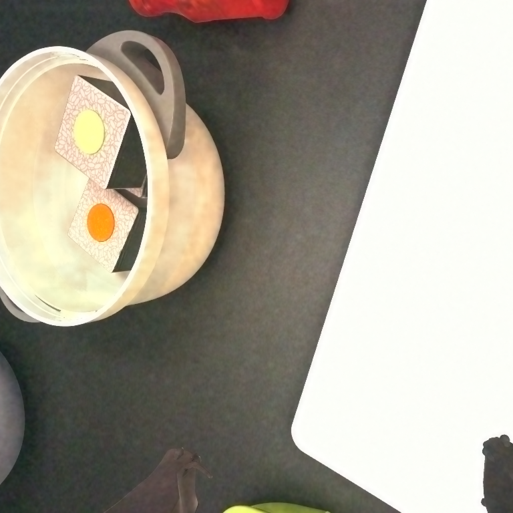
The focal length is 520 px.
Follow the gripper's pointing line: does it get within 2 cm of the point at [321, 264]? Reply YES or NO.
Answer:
NO
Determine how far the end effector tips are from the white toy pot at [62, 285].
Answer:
About 20.2 cm
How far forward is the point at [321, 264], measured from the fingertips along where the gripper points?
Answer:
About 12.2 cm
